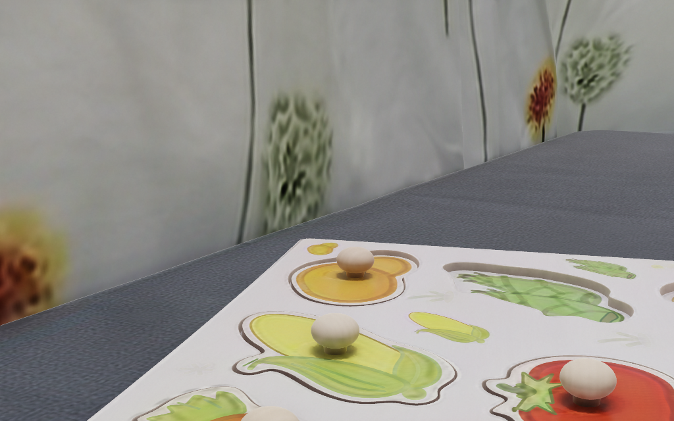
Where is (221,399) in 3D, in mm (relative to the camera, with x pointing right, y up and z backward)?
(-29, -48, -221)

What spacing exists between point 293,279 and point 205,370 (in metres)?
0.090

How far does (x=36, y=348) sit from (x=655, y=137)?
2.365 ft

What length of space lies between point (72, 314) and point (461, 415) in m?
0.161

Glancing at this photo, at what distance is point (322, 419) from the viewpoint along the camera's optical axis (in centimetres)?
21.1

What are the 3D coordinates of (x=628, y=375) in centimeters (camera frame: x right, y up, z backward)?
(8.0, -4.5, -23.7)

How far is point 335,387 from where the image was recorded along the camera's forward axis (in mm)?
229

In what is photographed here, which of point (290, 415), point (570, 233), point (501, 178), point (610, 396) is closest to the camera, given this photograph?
point (290, 415)

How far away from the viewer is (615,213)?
492mm

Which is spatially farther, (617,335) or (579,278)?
(579,278)

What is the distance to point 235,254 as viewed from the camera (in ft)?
1.305

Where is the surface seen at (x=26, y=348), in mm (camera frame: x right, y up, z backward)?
(-100, -44, -279)

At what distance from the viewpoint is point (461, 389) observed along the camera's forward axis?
0.229m

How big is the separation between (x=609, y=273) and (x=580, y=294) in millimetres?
20

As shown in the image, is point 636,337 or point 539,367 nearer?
point 539,367

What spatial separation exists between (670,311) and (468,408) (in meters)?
0.107

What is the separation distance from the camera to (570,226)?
0.458 m

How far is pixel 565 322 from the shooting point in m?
0.279

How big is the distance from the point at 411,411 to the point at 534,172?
17.80 inches

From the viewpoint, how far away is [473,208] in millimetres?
505

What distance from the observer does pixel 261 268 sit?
1.232 feet

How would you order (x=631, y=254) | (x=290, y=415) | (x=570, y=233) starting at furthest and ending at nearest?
1. (x=570, y=233)
2. (x=631, y=254)
3. (x=290, y=415)

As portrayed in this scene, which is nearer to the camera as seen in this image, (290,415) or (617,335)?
(290,415)
